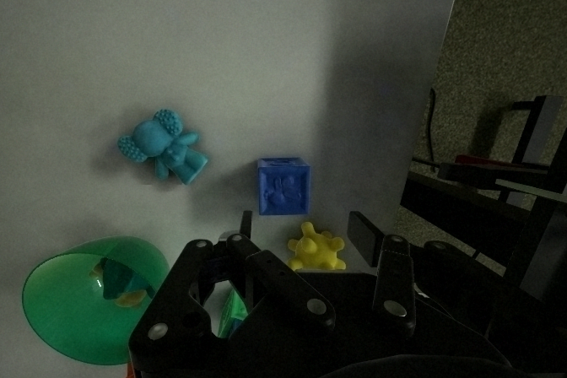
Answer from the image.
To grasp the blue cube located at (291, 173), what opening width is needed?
5.4 cm
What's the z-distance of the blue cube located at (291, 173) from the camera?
22.2 cm
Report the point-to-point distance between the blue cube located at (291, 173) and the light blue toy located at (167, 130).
14.0 cm
